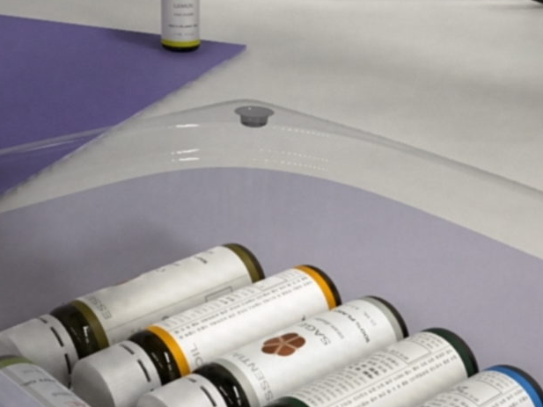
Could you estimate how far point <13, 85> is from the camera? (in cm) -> Roughly 55.4 cm.
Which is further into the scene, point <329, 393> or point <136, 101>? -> Point <136, 101>.
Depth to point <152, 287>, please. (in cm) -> Roughly 28.6 cm.
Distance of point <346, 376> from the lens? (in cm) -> Roughly 24.7 cm.
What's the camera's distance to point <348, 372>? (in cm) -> Roughly 24.9 cm.
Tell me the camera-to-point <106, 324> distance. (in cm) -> Roughly 27.4 cm.
